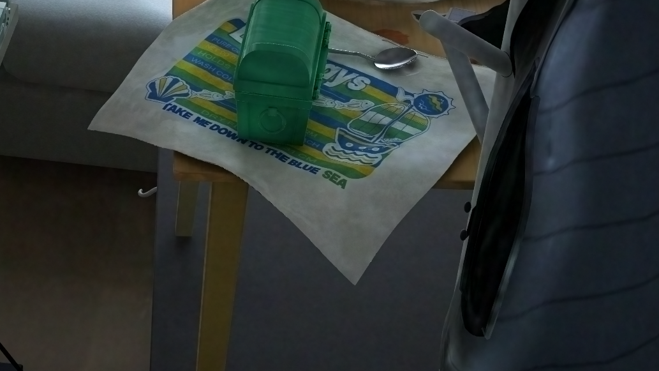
How far does the camera sit from the spot at pixel <42, 346>, in m? Number only.
Answer:
3.23
The green box at <291, 44> is how far from the camera, in m? Number only.
Answer:
2.04
camera to the spot at pixel <452, 226> longer than camera to the spoon at <386, 59>? Write 1 for yes and 0 for no.
Answer:
1
How far does the camera sit from the spot at pixel <206, 12>, in m? Number only.
Answer:
2.24
Please give distance of the spoon at <386, 59> from the spot at pixel <452, 226>. Give it in m. Number only.
Answer:
0.68
I'm trying to tell which is farther from the camera, the spot at pixel <316, 105> or the spot at pixel <353, 325>.
Answer:
spot at pixel <353, 325>
